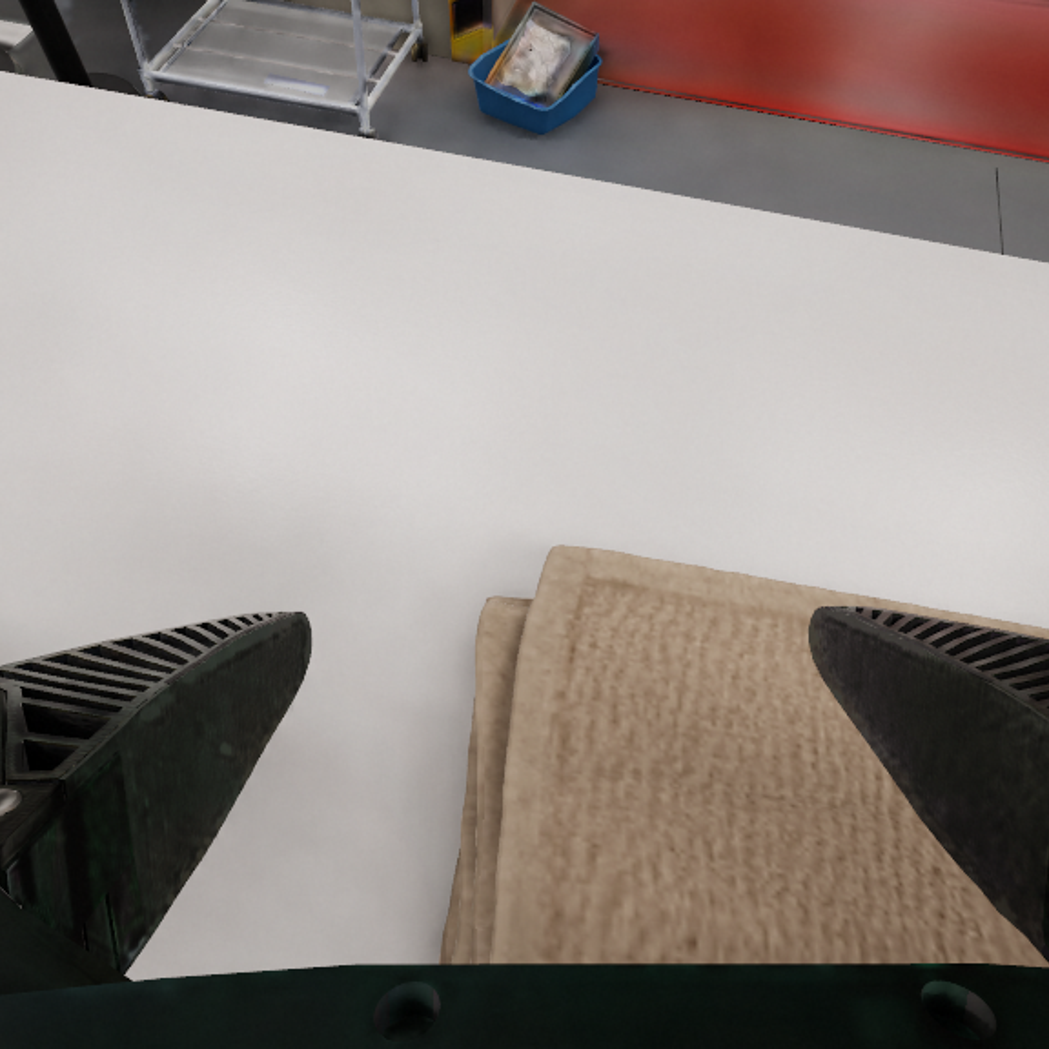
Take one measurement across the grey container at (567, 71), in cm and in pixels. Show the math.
Physical span ≈ 19.6 cm
Opposite edges: (509, 38), (578, 80)
Span in the image = sqrt((578 - 509)^2 + (80 - 38)^2) = 81 px
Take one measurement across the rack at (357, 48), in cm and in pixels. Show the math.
Physical span ≈ 58.1 cm
Opposite edges: (138, 70), (397, 70)
Span in the image = 397 - 138 = 259 px
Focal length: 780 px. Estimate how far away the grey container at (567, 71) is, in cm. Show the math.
Distance = focal length * physical span / span in the image = 780 * 19.6 / 81 = 188.7 cm
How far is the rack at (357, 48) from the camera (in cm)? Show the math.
Distance = focal length * physical span / span in the image = 780 * 58.1 / 259 = 175.0 cm
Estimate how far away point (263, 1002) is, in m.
0.035
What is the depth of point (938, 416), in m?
0.405
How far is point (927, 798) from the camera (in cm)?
10.8
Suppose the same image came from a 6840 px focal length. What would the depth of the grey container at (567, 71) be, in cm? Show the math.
Distance = focal length * physical span / span in the image = 6840 * 19.6 / 81 = 1655.1 cm
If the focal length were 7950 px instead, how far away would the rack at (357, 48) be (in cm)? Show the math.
Distance = focal length * physical span / span in the image = 7950 * 58.1 / 259 = 1783.4 cm
